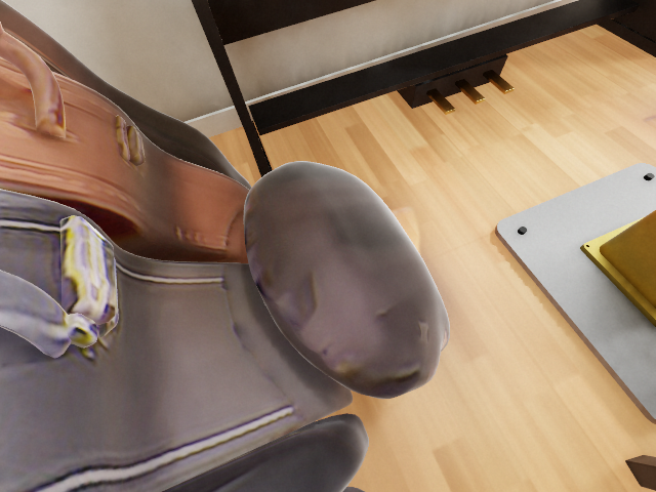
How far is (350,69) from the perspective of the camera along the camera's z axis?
0.955 m

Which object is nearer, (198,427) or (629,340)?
(198,427)

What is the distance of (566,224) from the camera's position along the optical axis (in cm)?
66.1

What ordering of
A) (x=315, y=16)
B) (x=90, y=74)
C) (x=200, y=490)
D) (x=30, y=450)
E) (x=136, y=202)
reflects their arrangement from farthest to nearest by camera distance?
(x=315, y=16) > (x=90, y=74) > (x=136, y=202) > (x=200, y=490) > (x=30, y=450)

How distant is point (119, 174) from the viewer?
0.829 feet

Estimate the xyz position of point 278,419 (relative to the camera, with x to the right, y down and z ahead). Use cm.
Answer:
(-4.3, 15.0, 25.3)

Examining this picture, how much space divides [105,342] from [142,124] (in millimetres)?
331

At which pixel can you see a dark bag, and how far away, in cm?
(341, 267), 27.0 cm

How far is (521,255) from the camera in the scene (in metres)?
0.635

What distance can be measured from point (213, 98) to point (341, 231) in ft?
2.629

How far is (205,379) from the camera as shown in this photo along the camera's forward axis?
239 mm

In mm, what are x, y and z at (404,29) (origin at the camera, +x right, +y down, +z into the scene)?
(241, -684, 924)

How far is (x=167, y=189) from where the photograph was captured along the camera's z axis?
1.074ft

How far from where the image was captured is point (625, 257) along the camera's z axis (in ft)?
1.857

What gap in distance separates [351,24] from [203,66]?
0.439m

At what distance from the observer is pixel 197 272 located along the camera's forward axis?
295 millimetres

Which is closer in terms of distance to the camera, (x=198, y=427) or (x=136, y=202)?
(x=198, y=427)

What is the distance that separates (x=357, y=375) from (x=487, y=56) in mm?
1047
